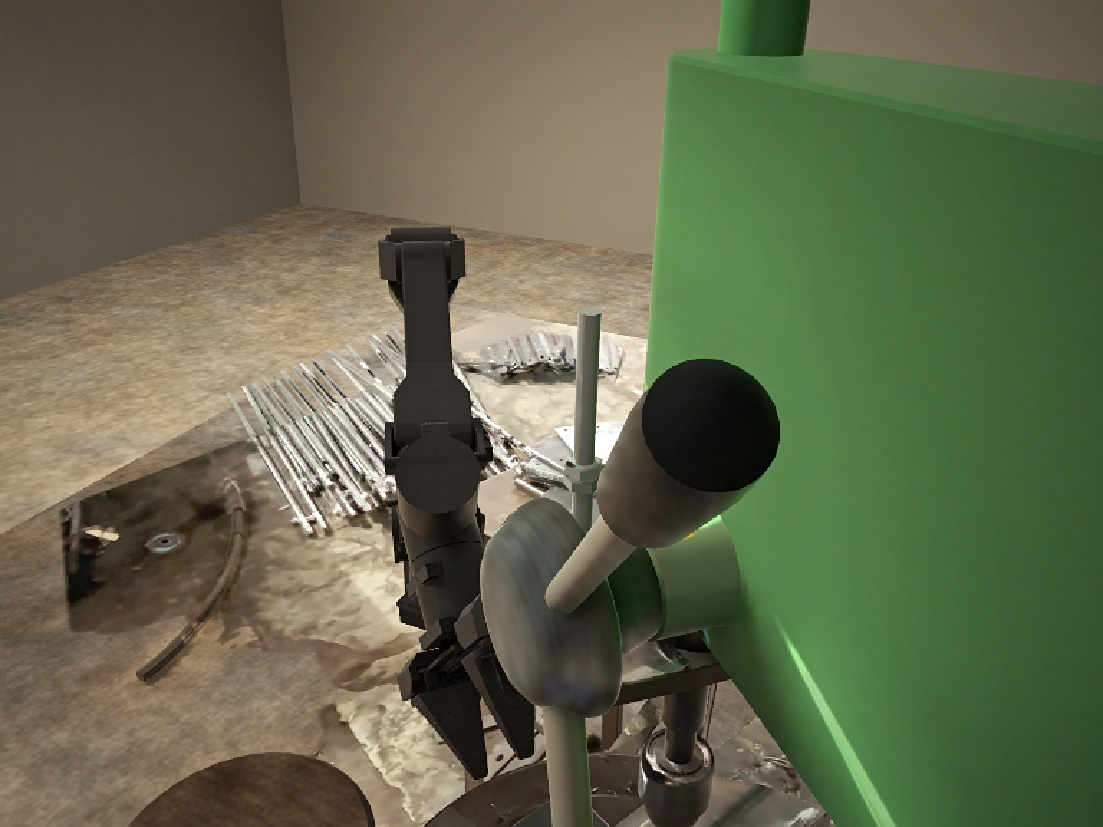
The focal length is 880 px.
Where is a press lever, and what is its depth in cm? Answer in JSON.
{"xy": [678, 475], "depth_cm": 12.3}
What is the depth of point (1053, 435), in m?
0.191
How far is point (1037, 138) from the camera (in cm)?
18.6
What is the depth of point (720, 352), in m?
0.326
